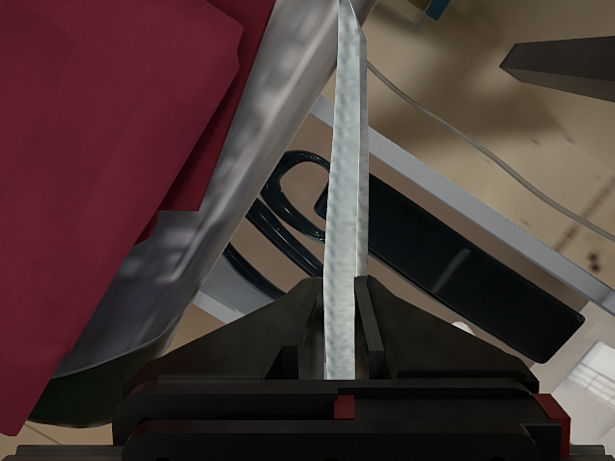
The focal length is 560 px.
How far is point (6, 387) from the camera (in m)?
0.23
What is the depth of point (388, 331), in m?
0.11
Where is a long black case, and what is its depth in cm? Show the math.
Location: (469, 269)
Edges: (438, 304), (477, 245)
Span in pixels = √((477 − 438)² + (304 − 245)²) = 71 px
Physical span ≈ 3.8 cm
Distance = focal length × physical span ÷ span in pixels = 560 × 3.8 ÷ 71 = 30.0 cm
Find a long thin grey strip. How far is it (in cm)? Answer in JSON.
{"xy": [339, 325], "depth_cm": 16.2}
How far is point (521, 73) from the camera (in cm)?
78.0
